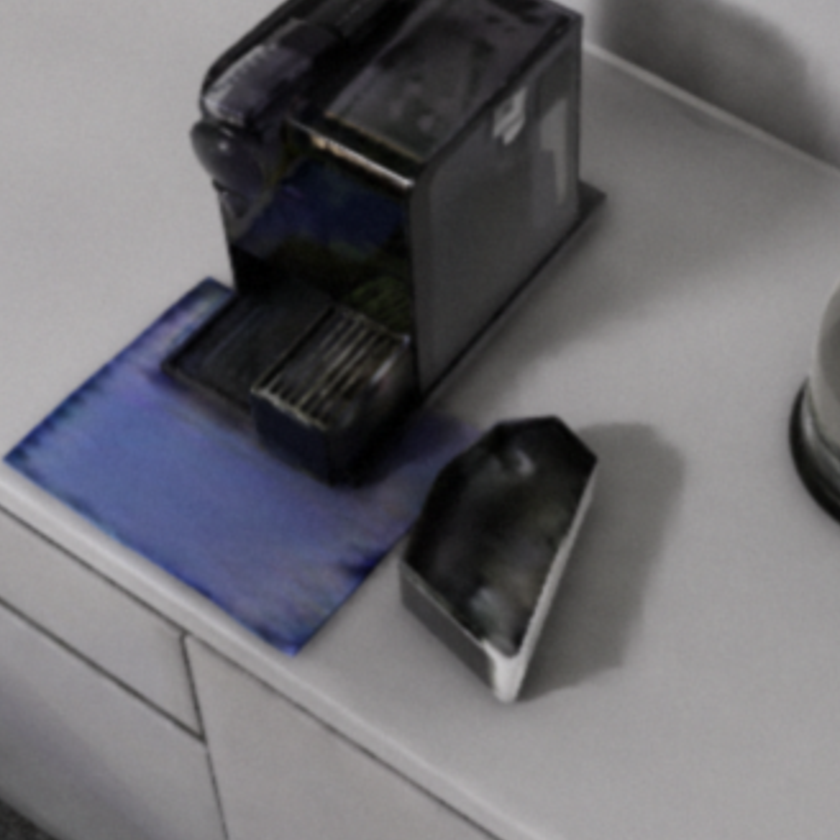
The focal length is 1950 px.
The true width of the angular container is 0.10 m.
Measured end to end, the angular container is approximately 0.17 m.
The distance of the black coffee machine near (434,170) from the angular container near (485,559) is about 0.26 m.
